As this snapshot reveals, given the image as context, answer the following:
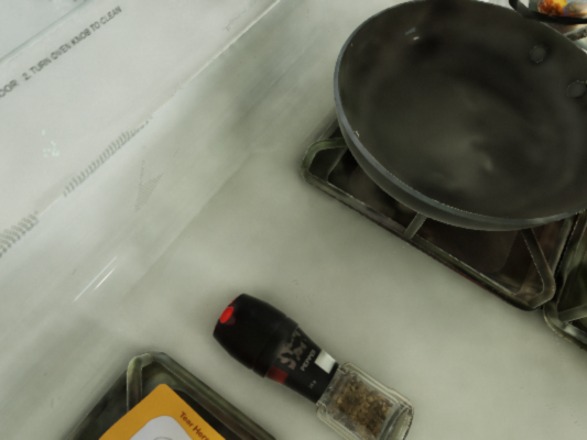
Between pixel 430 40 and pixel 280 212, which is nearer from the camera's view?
pixel 280 212

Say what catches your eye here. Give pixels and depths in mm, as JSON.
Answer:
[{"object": "grinder", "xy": [341, 396], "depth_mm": 222}, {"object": "black frying pan", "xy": [458, 151], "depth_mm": 302}, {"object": "grate", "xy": [544, 290], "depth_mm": 269}]

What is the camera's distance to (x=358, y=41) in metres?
0.304

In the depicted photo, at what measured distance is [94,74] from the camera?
159 millimetres

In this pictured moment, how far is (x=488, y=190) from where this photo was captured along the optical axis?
28.8cm

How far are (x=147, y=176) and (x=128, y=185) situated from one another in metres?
0.016

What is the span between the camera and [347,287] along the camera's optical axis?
0.291 m

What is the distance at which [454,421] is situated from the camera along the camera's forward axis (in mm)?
255

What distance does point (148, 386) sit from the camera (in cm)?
25.8

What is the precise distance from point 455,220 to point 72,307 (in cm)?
25.3

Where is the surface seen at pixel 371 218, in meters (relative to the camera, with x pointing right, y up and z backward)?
(0.063, 0.001, -0.318)

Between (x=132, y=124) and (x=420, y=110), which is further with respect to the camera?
(x=420, y=110)

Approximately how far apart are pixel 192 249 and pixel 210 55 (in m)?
0.145

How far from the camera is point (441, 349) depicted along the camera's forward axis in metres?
0.275

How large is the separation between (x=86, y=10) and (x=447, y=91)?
27.5 centimetres

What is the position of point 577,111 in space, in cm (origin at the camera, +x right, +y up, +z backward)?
(21.9, 8.3, -30.5)

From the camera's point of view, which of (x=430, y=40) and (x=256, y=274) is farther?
(x=430, y=40)

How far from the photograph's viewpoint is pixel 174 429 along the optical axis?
198 mm
